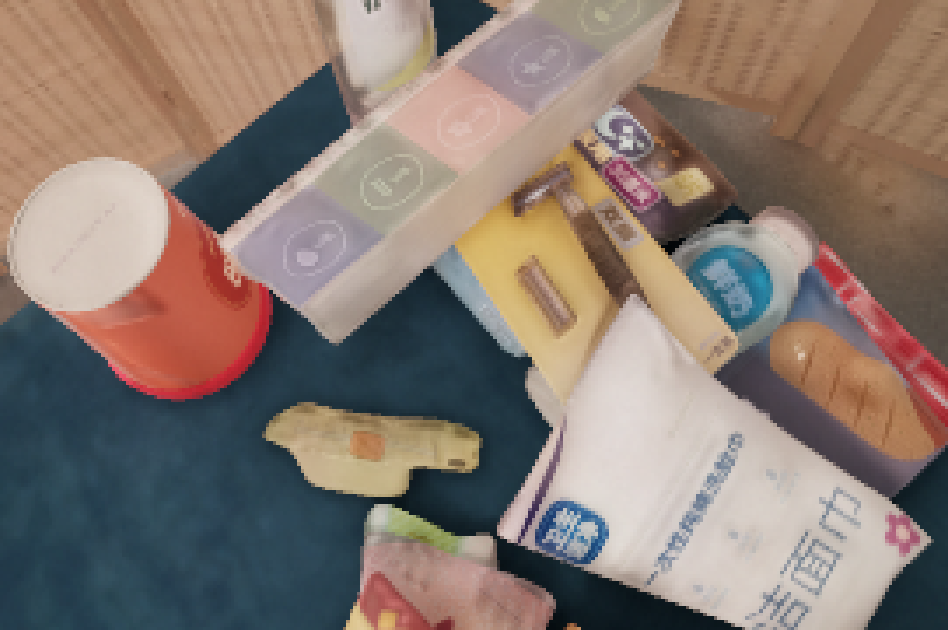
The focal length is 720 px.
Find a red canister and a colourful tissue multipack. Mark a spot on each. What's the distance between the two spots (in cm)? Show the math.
Red canister: pixel (159, 285), depth: about 36.3 cm
Colourful tissue multipack: pixel (348, 274), depth: about 35.1 cm
Gap in the image plane: about 9.6 cm
Depth gap = 36.3 - 35.1 = 1.2 cm
Straight-line distance = sqrt(gap in the image plane^2 + depth gap^2) = sqrt(9.6^2 + 1.2^2) = 9.7 cm
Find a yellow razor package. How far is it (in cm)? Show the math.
Position in the image: (547, 225)
Opposite edges: (528, 354), (657, 244)
Size in the image = sqrt((657 - 528)^2 + (354 - 244)^2) = 170 px
True size: about 9.1 cm
Depth = focal length * true size / size in the image = 720 * 9.1 / 170 = 38.5 cm
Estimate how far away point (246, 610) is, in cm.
41.9
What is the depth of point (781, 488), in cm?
33.5
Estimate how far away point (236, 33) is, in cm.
117.7
